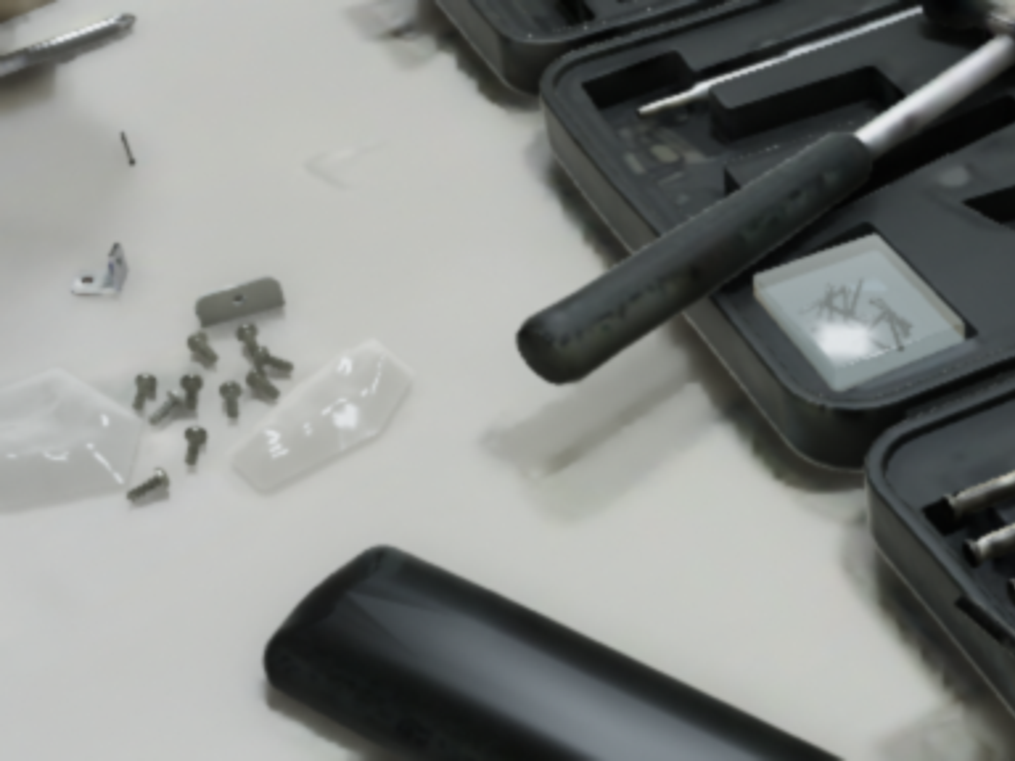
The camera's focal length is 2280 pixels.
How long is the small clear bag at 281,442 in reality?

I make the small clear bag at 281,442 about 5.9 centimetres.

Tell me the distance between the small clear bag at 281,442 and the black handled hammer at 733,233.

14.3 centimetres

What's the distance to the small clear bag at 281,442 from the camera position?

That's 65.3 centimetres.

